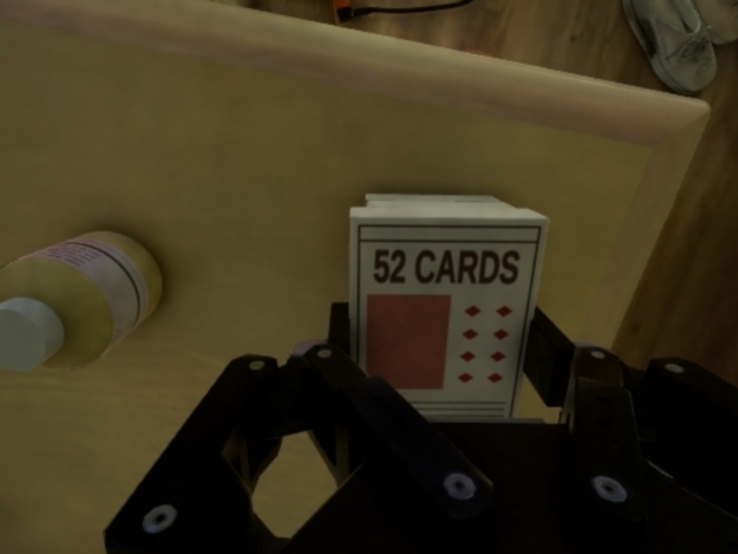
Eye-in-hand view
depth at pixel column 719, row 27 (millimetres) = 842
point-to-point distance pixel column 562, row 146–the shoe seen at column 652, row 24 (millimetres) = 876
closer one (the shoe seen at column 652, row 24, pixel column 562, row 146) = pixel column 562, row 146
